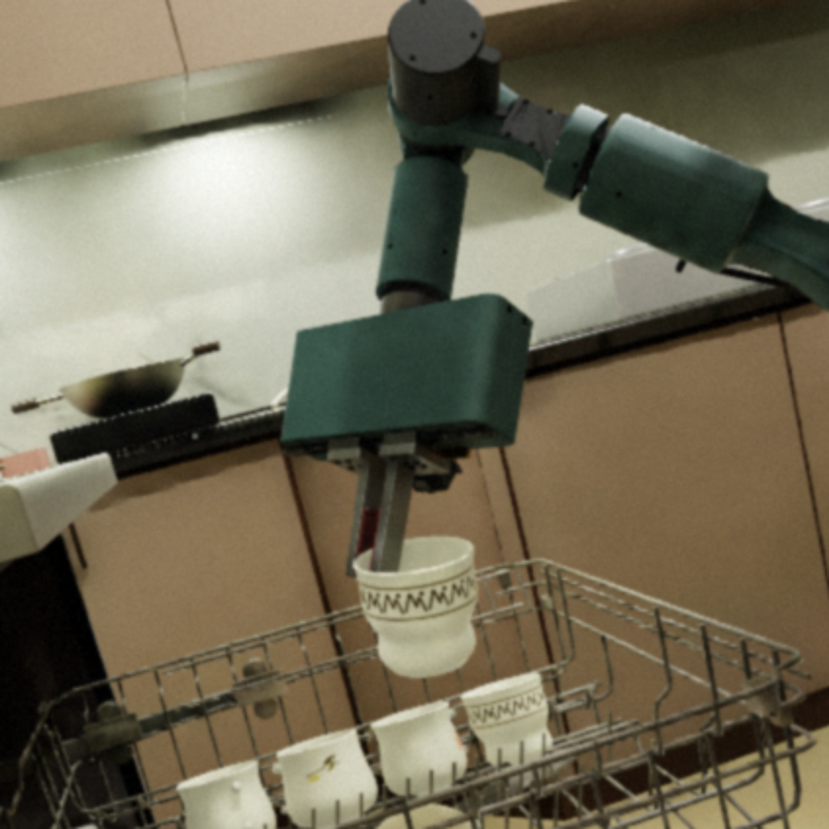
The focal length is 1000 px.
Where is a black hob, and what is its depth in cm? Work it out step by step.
Position in the image: (149, 430)
Edges: (53, 449), (217, 408)
Size in pixels = √((217 − 53)² + (449 − 408)²) = 169 px
Actual size ≈ 29.7 cm
Depth = focal length × actual size ÷ size in pixels = 1000 × 29.7 ÷ 169 = 175.7 cm
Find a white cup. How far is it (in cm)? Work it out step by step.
Position in the image: (439, 571)
Edges: (366, 616), (476, 598)
Size in pixels = √((476 − 366)² + (616 − 598)²) = 111 px
Actual size ≈ 6.1 cm
Depth = focal length × actual size ÷ size in pixels = 1000 × 6.1 ÷ 111 = 55.0 cm
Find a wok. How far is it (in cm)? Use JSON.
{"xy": [161, 383], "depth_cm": 194.0}
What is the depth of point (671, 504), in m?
1.778
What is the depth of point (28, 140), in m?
1.960
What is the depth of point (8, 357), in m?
2.094
